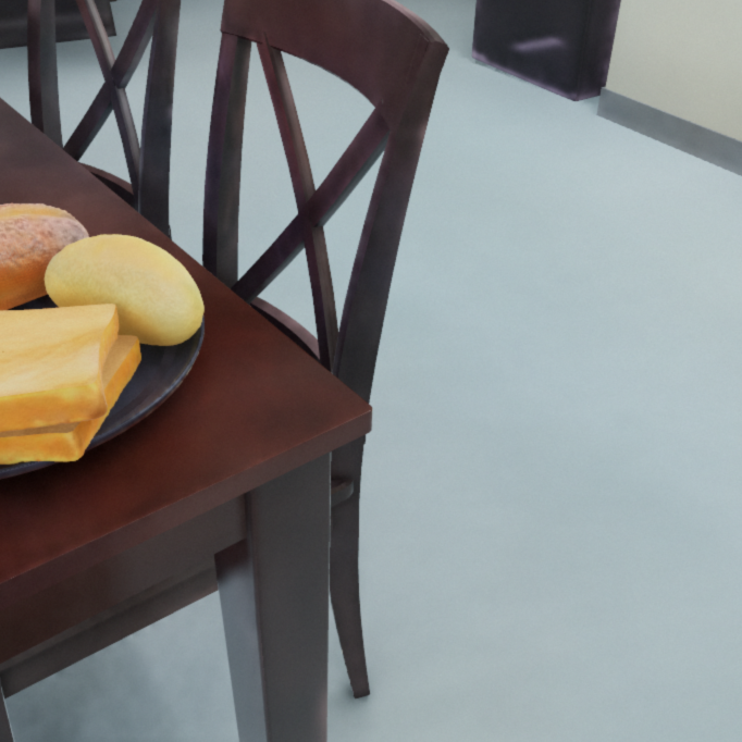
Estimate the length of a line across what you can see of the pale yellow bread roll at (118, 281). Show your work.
Actual size ≈ 10.9 cm
Endpoints: (57, 252), (202, 320)
Apparent size = sqrt((202 - 57)^2 + (320 - 252)^2) = 160 px
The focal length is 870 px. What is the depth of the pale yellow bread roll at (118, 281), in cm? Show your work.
Distance from the camera = focal length * actual size / apparent size = 870 * 10.9 / 160 = 59.3 cm
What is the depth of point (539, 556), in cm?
145.2
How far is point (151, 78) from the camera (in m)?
1.158
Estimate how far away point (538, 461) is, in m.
1.649
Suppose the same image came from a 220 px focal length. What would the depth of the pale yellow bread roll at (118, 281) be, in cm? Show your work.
Distance from the camera = focal length * actual size / apparent size = 220 * 10.9 / 160 = 15.0 cm
